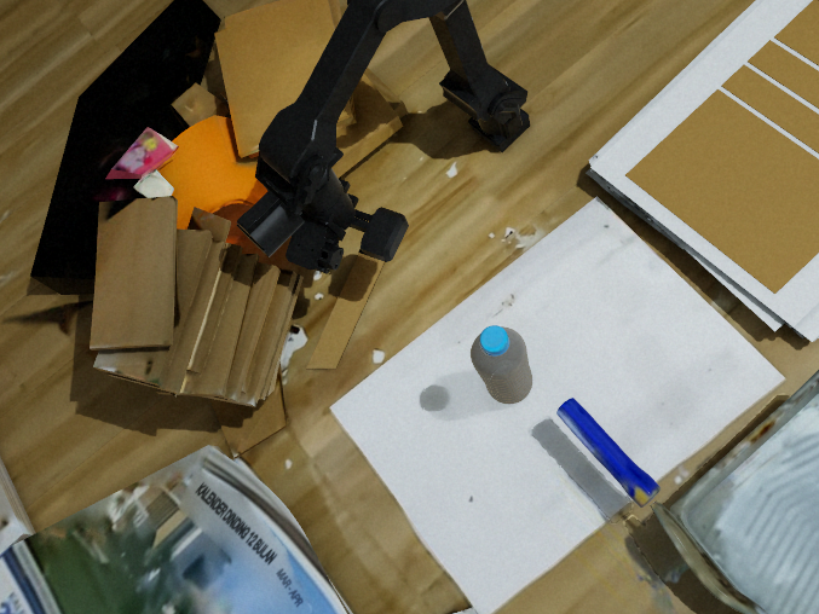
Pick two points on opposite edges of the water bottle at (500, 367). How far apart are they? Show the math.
Actual span ≈ 5.9 cm
Endpoints: (479, 374), (528, 358)
Span in the image = √((528 - 479)² + (374 - 358)²) = 52 px
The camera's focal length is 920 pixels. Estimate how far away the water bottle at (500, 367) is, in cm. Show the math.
Depth = focal length · actual span / span in the image = 920 · 5.9 / 52 = 104.4 cm
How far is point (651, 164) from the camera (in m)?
1.22
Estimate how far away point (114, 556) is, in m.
1.25
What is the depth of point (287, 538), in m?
1.20
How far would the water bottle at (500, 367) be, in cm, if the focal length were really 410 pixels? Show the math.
Depth = focal length · actual span / span in the image = 410 · 5.9 / 52 = 46.5 cm
